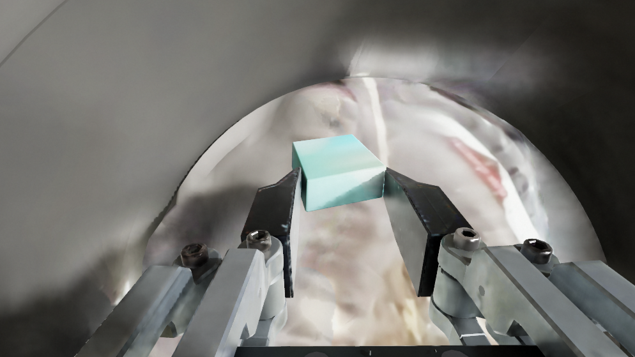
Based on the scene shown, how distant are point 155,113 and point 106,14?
60 millimetres

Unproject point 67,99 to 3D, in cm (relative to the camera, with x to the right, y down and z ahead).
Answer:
(-10.7, -3.4, 13.3)

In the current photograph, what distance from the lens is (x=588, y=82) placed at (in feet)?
0.623

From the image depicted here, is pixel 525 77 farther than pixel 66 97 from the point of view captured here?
Yes

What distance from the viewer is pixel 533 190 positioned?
21.0 centimetres

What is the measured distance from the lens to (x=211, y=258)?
6.6 cm

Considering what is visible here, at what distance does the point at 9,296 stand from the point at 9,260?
1.4cm

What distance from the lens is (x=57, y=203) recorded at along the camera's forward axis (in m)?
0.144

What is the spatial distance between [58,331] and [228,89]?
16.1cm

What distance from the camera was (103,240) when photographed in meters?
0.175

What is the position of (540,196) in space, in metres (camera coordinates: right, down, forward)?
(0.151, 0.012, 0.211)

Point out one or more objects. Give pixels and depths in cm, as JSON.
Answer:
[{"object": "pale turquoise box", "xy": [354, 171], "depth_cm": 12.1}]

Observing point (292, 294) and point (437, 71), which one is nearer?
point (292, 294)

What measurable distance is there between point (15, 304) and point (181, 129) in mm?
119

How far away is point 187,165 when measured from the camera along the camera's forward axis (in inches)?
9.11

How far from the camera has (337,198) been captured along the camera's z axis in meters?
0.123

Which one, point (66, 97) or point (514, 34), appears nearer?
point (66, 97)

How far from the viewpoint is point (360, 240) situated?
188 millimetres
